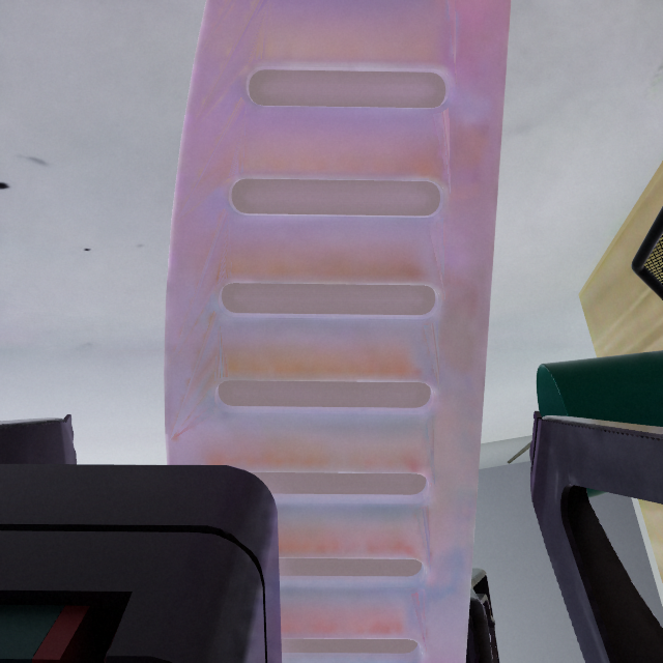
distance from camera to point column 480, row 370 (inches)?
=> It's roughly 4.5 inches from the lens.
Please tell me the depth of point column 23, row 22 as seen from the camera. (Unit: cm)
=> I'd say 25.5 centimetres.
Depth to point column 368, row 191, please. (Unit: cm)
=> Estimated at 11.6 centimetres.
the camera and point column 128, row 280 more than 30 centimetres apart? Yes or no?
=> yes
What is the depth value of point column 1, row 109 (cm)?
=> Looks like 30.0 centimetres.
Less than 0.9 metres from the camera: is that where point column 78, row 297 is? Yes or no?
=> yes
